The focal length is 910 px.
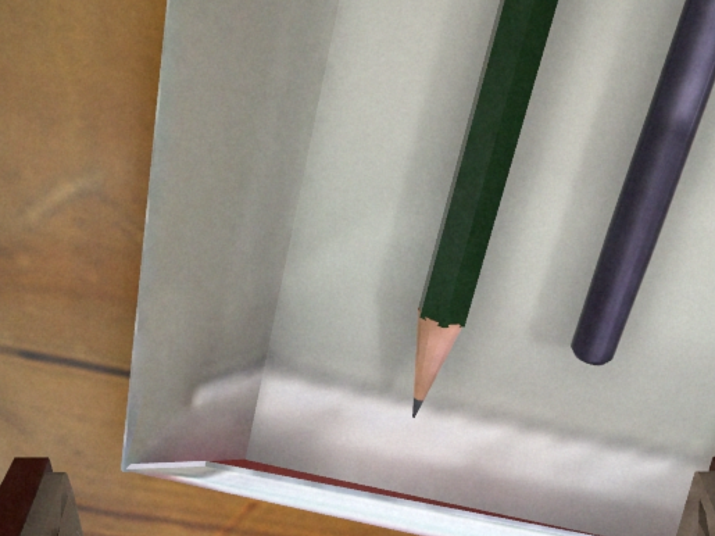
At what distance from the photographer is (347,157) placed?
0.133m

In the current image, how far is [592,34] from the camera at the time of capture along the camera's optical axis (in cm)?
12.6

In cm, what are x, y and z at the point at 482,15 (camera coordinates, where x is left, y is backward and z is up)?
(-1.7, -12.5, 3.5)

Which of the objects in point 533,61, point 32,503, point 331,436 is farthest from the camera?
point 331,436

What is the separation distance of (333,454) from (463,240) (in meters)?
0.046

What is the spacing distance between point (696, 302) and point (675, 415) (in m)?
0.020

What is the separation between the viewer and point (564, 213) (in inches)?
5.32

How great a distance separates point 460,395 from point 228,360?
1.47 inches

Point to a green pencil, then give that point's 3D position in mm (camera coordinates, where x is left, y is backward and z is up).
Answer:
[511,39], at (-20, -118, 30)

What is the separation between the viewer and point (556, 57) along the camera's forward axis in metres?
0.127

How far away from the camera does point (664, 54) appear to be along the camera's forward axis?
0.126m

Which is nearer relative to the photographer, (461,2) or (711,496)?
(711,496)

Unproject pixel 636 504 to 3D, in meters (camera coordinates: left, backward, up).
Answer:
(-0.047, -0.154, -0.040)

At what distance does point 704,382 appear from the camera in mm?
145

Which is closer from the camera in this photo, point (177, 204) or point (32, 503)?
point (32, 503)

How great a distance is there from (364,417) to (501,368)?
2.4 centimetres

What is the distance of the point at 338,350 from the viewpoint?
14.4 cm

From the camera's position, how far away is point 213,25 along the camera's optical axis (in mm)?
116
